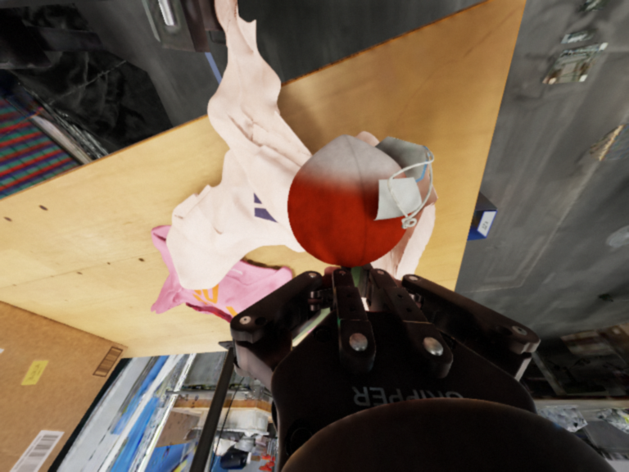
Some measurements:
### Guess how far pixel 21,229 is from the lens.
0.31 m

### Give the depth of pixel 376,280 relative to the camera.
0.12 m

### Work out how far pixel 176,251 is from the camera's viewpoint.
0.26 m

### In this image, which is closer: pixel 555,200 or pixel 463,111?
pixel 463,111

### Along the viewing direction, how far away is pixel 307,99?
0.18 m

